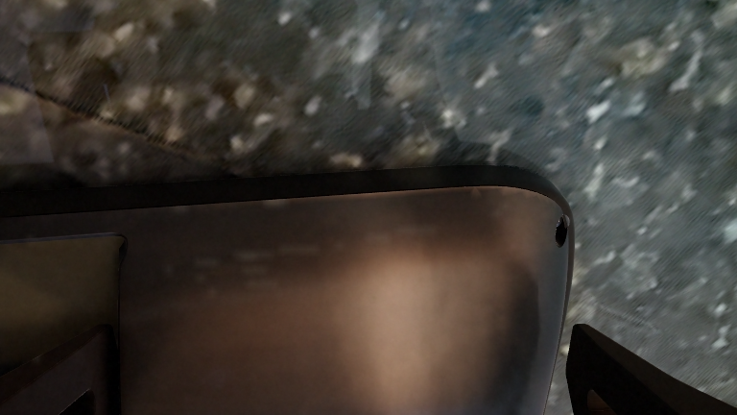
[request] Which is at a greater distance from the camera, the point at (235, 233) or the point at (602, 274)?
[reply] The point at (602, 274)
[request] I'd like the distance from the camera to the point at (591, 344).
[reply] About 138 mm
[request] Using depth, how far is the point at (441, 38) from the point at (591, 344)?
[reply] About 75 mm
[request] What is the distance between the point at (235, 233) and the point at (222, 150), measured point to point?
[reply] About 22 mm
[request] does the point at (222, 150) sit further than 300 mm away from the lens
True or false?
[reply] False
